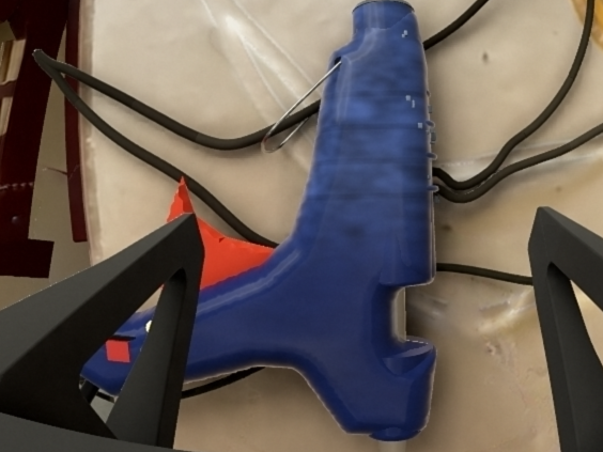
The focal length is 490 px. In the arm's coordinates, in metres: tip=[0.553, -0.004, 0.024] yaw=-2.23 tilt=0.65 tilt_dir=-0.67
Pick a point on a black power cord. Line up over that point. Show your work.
Black power cord: at (435, 170)
Spot straight below the gripper: (364, 224)
Gap right in the picture: about 0.029 m
Gap up in the picture: about 0.021 m
Picture right, in the arm's axes = (cos(yaw), sin(yaw)) = (cos(-2.23), sin(-2.23)) = (-0.612, -0.790)
Picture up, in the arm's axes = (-sin(yaw), cos(yaw)) = (0.790, -0.612)
Move = gap right * picture right + gap up * picture up = 0.029 * (-0.612, -0.790) + 0.021 * (0.790, -0.612) = (-0.001, -0.036) m
Target = tip + move = (0.553, -0.004) + (-0.001, -0.036) = (0.552, -0.040) m
Length of the move = sqrt((-0.001)^2 + (-0.036)^2) = 0.036 m
Lined up to begin with (within 0.02 m)? 0.036 >= 0.02, so no
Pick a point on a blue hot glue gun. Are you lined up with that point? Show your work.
Blue hot glue gun: at (375, 165)
Spot straight below the gripper: (364, 224)
Gap right in the picture: about 0.004 m
Gap up in the picture: about 0.021 m
Picture right, in the arm's axes = (cos(yaw), sin(yaw)) = (cos(-2.23), sin(-2.23)) = (-0.612, -0.790)
Picture up, in the arm's axes = (-sin(yaw), cos(yaw)) = (0.790, -0.612)
Move = gap right * picture right + gap up * picture up = 0.004 * (-0.612, -0.790) + 0.021 * (0.790, -0.612) = (0.014, -0.016) m
Target = tip + move = (0.553, -0.004) + (0.014, -0.016) = (0.567, -0.020) m
Length of the move = sqrt(0.014^2 + (-0.016)^2) = 0.021 m
Lined up (within 0.02 m)? 0.021 >= 0.02, so no
